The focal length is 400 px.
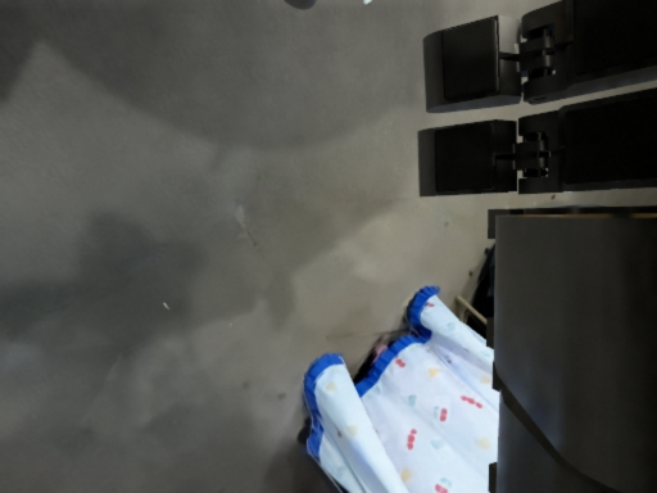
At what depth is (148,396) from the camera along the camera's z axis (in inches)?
47.33

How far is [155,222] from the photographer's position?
1.051 m

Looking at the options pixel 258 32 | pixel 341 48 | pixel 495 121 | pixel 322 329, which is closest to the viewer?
pixel 495 121

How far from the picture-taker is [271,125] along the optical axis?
1112mm

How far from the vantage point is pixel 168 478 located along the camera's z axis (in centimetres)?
133.5

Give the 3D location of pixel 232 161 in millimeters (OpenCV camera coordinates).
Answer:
(-260, -232, 1094)

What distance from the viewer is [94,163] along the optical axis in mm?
942

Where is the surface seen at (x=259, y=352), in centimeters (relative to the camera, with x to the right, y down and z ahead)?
(-22.9, 35.4, 134.4)

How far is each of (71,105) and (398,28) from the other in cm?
90.3

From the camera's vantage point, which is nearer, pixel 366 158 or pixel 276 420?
pixel 366 158

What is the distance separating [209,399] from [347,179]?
33.20 inches

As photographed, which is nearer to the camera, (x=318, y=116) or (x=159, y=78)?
(x=159, y=78)

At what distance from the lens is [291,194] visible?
3.973ft

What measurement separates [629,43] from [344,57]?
3.804 ft

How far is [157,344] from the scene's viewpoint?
1163 mm

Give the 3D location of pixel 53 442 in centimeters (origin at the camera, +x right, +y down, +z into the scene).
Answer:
(-76.0, 54.0, 111.1)

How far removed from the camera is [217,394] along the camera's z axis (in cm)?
131.9

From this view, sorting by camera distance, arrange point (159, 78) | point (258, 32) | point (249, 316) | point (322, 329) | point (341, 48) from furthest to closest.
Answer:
point (322, 329) → point (249, 316) → point (341, 48) → point (258, 32) → point (159, 78)

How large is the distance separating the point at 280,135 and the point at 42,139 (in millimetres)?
557

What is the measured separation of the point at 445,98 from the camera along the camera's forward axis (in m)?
0.125

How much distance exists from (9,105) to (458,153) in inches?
40.65

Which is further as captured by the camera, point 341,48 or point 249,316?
point 249,316

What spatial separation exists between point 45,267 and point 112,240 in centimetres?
15.6
